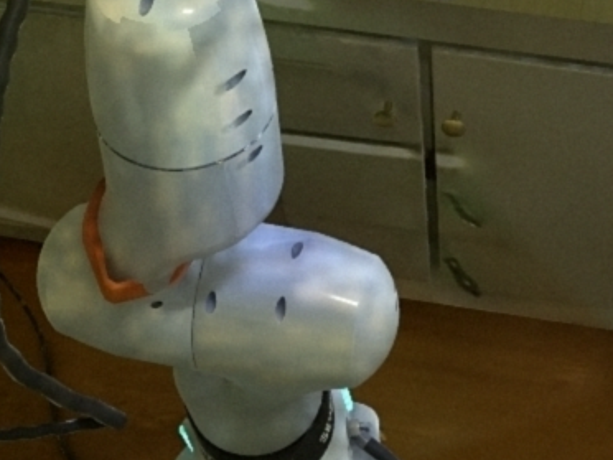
Give the 3D distance separating the spot at (5, 68) and the spot at (475, 244). I need it in m. Round it.
=> 1.3 m.
What's the range from the camera to the spot at (475, 244) in m? Round it.
=> 2.0 m.
Which is farther away in this picture, the spot at (5, 68) or the spot at (74, 75)?
=> The spot at (74, 75).
Given 1.8 m, is the spot at (12, 307) nearer the camera than that? True or false?
=> False.
Which one is more distant from the lens: the spot at (313, 455) or the spot at (460, 266)?
=> The spot at (460, 266).
